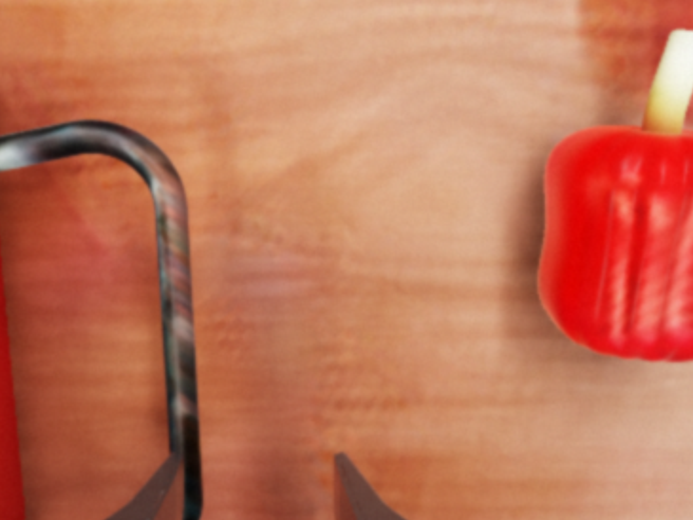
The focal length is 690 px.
Input: Camera-wise, the red toy bell pepper near (x=625, y=226) or point (x=99, y=334), which is closer? Reply in plain English.
Output: The red toy bell pepper near (x=625, y=226) is nearer the lens.
Input: What's the depth of point (x=158, y=505) in this frame, in metres? A rough figure will do. Reply in plain English.
Output: Roughly 0.13 m from the viewpoint.
Input: Work out how far point (x=612, y=429) is from the camera's viewpoint. Use metres. A rough figure will do. Reply in plain English.
Output: I'd estimate 0.21 m.
